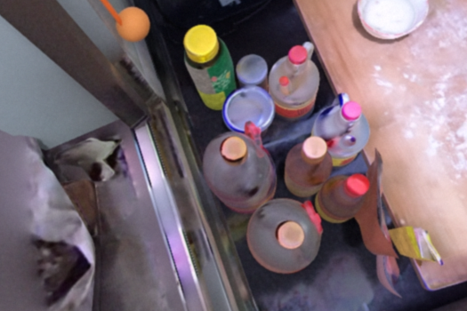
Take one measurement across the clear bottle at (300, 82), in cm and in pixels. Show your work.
Physical size ≈ 8.2 cm
Endpoints: (268, 82), (319, 82)
Size in the image = 319 − 268 = 51 px
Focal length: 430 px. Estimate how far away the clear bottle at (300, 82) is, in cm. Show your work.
Depth = focal length × physical size ÷ size in the image = 430 × 8.2 ÷ 51 = 69.1 cm
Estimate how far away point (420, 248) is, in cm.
62.9
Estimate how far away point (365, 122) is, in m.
0.67
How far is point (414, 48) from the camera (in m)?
0.80
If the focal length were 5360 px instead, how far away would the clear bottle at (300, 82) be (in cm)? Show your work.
Depth = focal length × physical size ÷ size in the image = 5360 × 8.2 ÷ 51 = 861.8 cm
